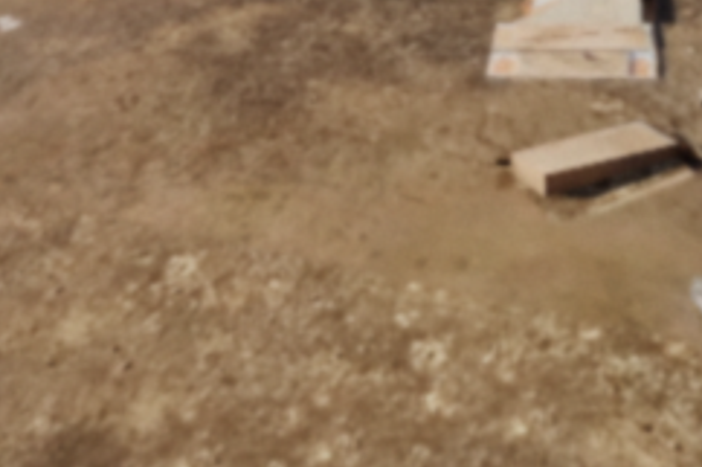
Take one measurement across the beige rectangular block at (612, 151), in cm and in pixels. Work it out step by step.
Physical size ≈ 26.4 cm
Edge pixels: (519, 176), (672, 136)
Size in the image = √((672 − 519)² + (176 − 136)²) = 158 px
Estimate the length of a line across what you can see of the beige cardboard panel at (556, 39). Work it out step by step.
Physical size ≈ 30.1 cm
Edge pixels: (493, 39), (646, 39)
Size in the image = 646 − 493 = 153 px
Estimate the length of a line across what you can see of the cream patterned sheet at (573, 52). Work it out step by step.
Physical size ≈ 31.9 cm
Edge pixels: (490, 52), (655, 52)
Size in the image = 655 − 490 = 165 px
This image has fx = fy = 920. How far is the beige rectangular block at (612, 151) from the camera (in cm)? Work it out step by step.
Depth = focal length × physical size ÷ size in the image = 920 × 26.4 ÷ 158 = 153.7 cm
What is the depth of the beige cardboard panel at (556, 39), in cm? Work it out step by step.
Depth = focal length × physical size ÷ size in the image = 920 × 30.1 ÷ 153 = 181.0 cm
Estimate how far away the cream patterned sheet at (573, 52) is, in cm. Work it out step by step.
Depth = focal length × physical size ÷ size in the image = 920 × 31.9 ÷ 165 = 177.9 cm
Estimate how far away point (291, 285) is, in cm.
136.8
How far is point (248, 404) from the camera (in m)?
1.196
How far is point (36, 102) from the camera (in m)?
1.907
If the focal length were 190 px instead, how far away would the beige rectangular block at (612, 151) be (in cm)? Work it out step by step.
Depth = focal length × physical size ÷ size in the image = 190 × 26.4 ÷ 158 = 31.7 cm
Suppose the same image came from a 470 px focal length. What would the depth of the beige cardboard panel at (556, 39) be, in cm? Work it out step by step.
Depth = focal length × physical size ÷ size in the image = 470 × 30.1 ÷ 153 = 92.5 cm
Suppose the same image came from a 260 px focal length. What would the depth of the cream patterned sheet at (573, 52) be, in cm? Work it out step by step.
Depth = focal length × physical size ÷ size in the image = 260 × 31.9 ÷ 165 = 50.3 cm
